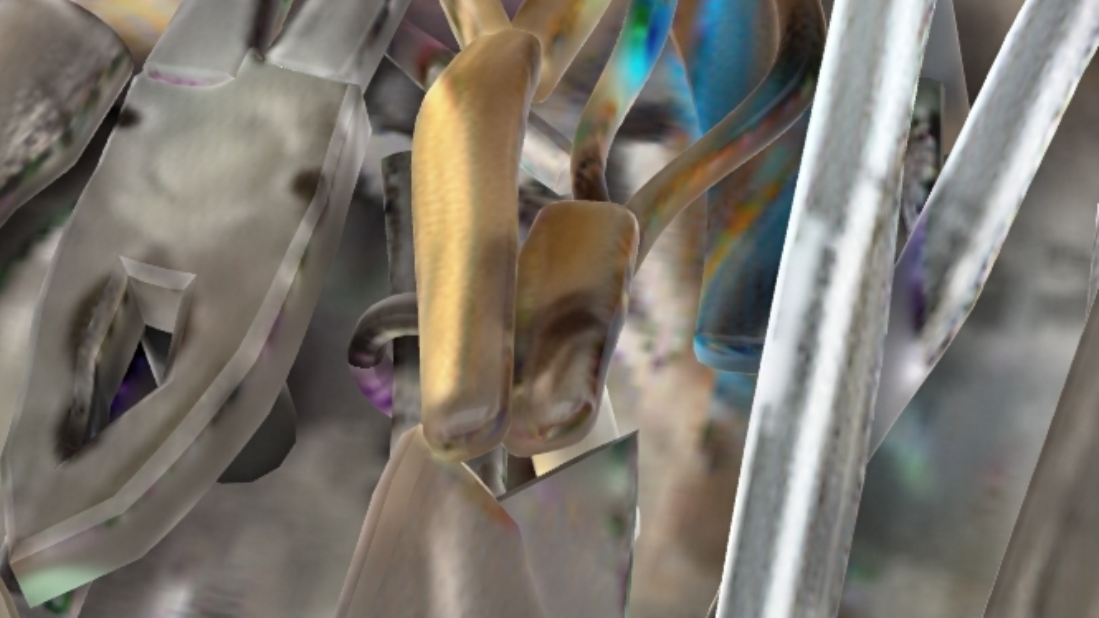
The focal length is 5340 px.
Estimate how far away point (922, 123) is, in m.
0.609
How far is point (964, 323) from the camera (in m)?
0.609
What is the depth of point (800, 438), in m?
0.565
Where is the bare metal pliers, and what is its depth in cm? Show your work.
Location: (185, 256)
Opposite edges: (117, 116), (351, 196)
Span in pixels = √((351 − 117)² + (196 − 116)²) = 247 px
Physical span ≈ 2.9 cm
Distance = focal length × physical span / span in pixels = 5340 × 2.9 / 247 = 62.7 cm
